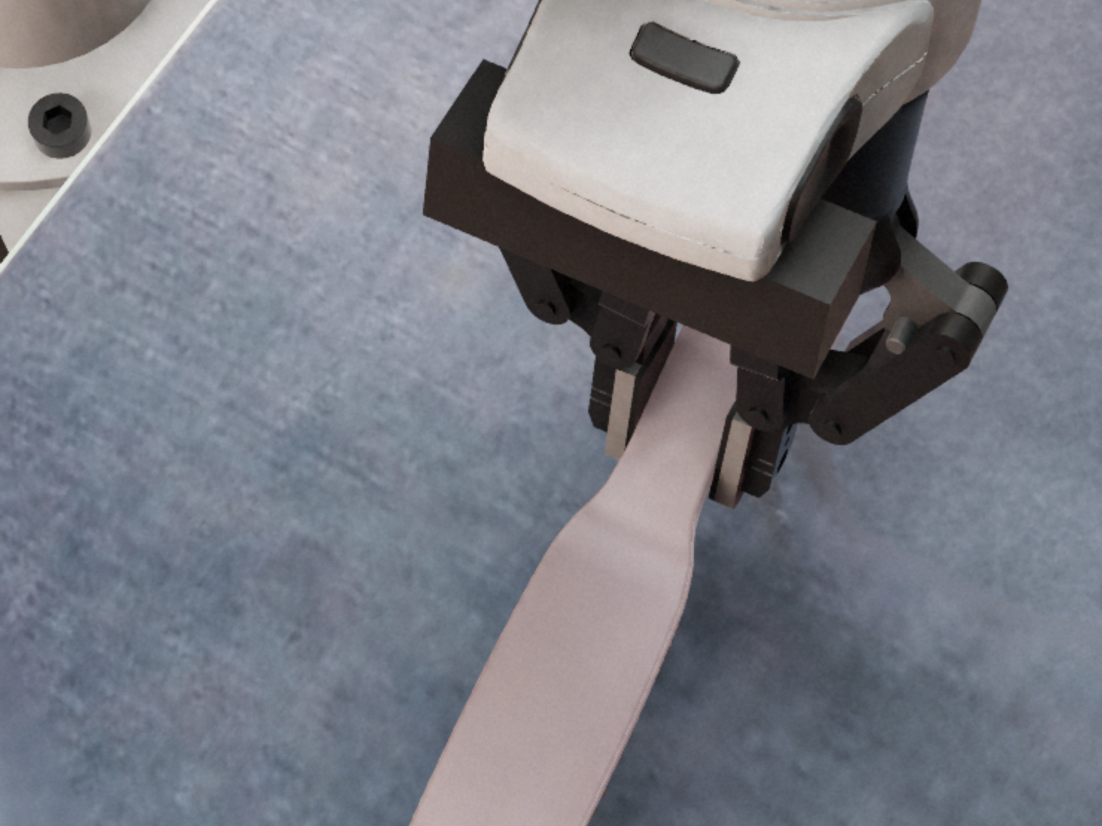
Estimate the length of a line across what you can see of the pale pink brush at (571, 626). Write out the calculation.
True span ≈ 3.8 cm
Edges: (518, 601), (660, 670)
Span in pixels = √((660 − 518)² + (670 − 601)²) = 158 px
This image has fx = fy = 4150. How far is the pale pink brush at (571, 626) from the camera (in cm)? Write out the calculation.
Distance from the camera = focal length × true span / span in pixels = 4150 × 3.8 / 158 = 99.8 cm
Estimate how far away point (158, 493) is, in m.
1.074
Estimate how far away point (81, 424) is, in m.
1.082
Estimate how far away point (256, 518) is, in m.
1.072
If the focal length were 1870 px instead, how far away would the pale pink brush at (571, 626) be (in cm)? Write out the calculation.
Distance from the camera = focal length × true span / span in pixels = 1870 × 3.8 / 158 = 45.0 cm
